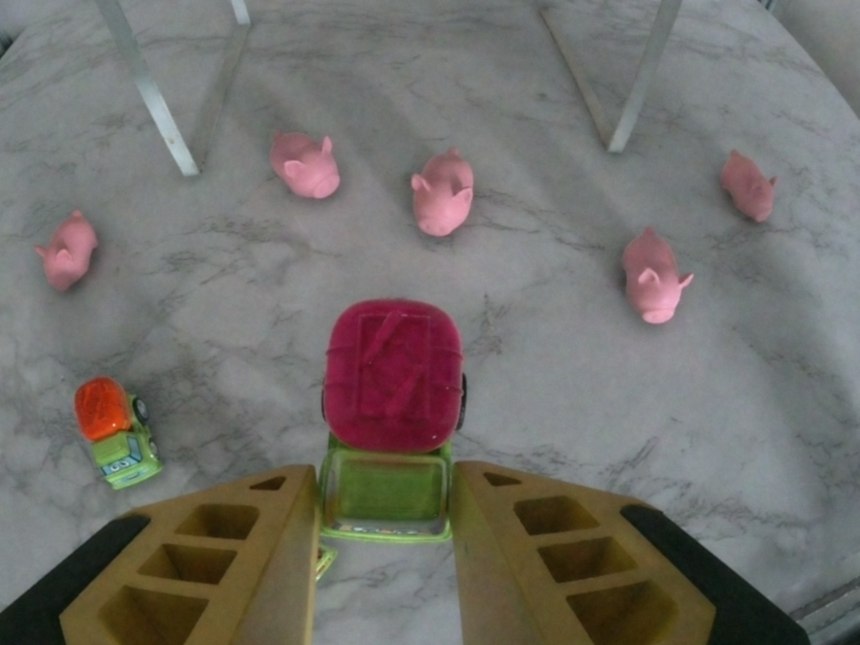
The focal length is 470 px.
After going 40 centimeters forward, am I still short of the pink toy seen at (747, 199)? No
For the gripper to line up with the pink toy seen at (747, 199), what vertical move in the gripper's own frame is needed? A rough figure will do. 4 centimeters up
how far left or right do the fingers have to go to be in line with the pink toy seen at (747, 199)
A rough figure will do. 25 centimeters to the right
